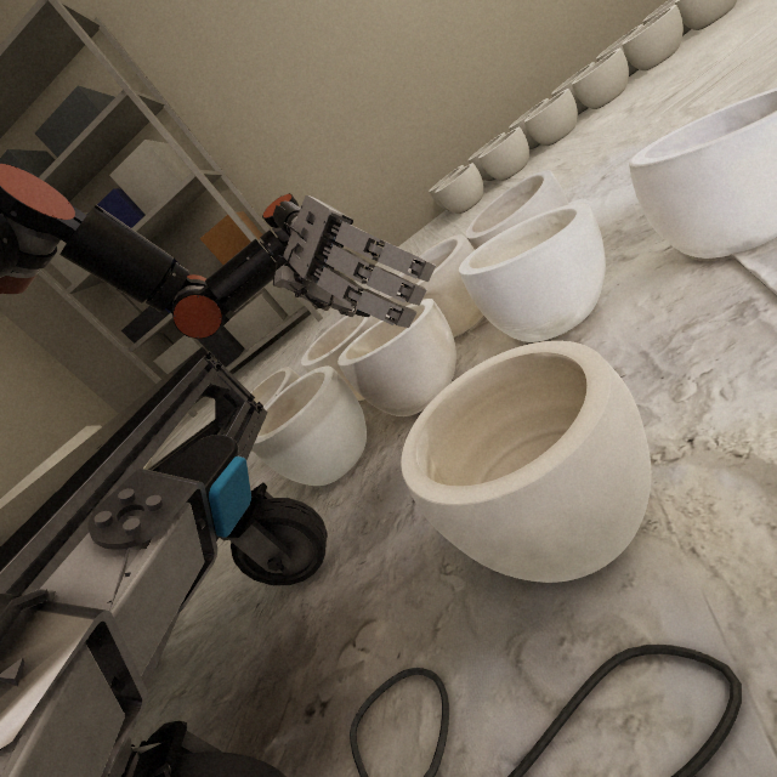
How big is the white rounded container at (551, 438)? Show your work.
Actual size ~ 23.6 cm
Edge pixels: (480, 363), (586, 575)
Size in the image = sqrt((586 - 480)**2 + (575 - 363)**2) = 237 px
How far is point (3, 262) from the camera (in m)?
0.665
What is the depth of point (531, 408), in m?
0.525
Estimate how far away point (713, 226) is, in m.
0.604
